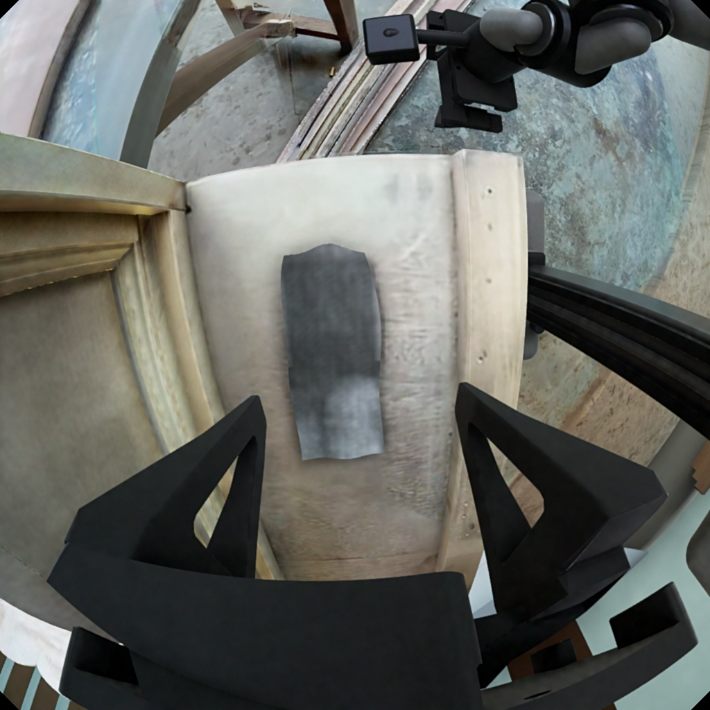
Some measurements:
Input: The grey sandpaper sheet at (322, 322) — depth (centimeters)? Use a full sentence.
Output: The distance from the camera to the grey sandpaper sheet at (322, 322) is 16.2 cm.
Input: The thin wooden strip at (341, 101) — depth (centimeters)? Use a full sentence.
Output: The distance from the camera to the thin wooden strip at (341, 101) is 71.3 cm.
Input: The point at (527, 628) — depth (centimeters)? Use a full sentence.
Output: The distance from the camera to the point at (527, 628) is 6.0 cm.
